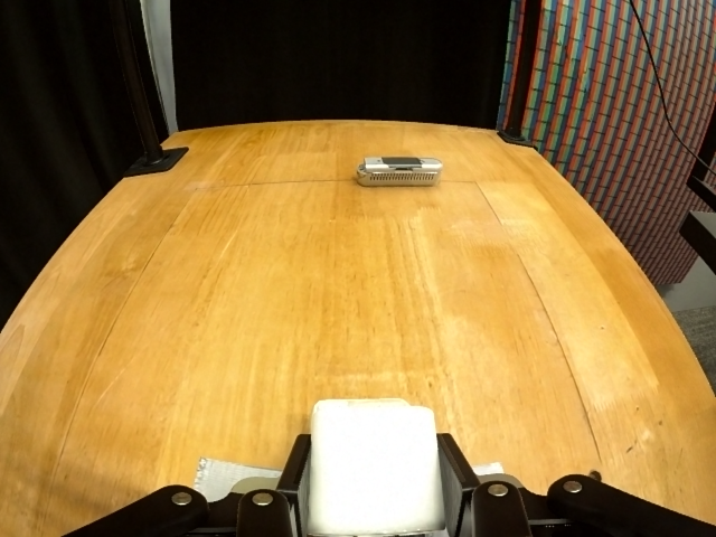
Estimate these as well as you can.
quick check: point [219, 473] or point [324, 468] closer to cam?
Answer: Point [324, 468]
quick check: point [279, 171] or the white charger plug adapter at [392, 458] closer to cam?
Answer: The white charger plug adapter at [392, 458]
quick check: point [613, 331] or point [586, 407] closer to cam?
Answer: Point [586, 407]
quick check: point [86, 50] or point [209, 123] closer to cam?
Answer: Point [86, 50]
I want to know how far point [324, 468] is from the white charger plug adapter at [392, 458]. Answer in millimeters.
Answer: 20 mm
